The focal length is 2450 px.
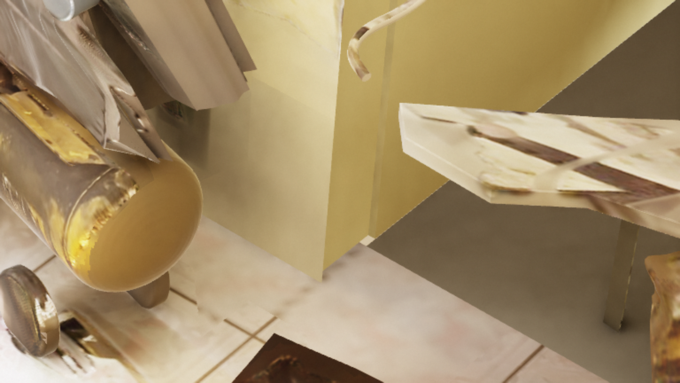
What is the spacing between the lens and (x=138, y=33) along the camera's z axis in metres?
2.909

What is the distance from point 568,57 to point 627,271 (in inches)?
21.05

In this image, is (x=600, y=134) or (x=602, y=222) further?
(x=602, y=222)

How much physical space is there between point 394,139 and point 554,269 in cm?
28.9

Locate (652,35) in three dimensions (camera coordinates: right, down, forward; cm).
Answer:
(48.3, -24.2, 379.7)

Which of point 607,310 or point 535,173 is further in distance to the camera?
point 607,310

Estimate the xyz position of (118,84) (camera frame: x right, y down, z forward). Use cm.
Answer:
(-26.4, -12.7, 292.0)

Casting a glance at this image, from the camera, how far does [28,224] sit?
3129 millimetres

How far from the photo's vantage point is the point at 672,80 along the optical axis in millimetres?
3709

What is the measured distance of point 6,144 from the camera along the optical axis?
3.120 metres

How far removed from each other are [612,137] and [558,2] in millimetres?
514

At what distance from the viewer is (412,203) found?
11.241 ft

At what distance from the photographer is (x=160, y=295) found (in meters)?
3.209

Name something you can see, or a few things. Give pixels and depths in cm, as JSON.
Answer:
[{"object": "marbled shelf", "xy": [562, 148], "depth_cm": 302.8}]

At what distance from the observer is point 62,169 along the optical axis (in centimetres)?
305.1

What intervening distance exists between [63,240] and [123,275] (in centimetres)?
8.7

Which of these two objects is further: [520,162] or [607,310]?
[607,310]

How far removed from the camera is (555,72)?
11.886 ft
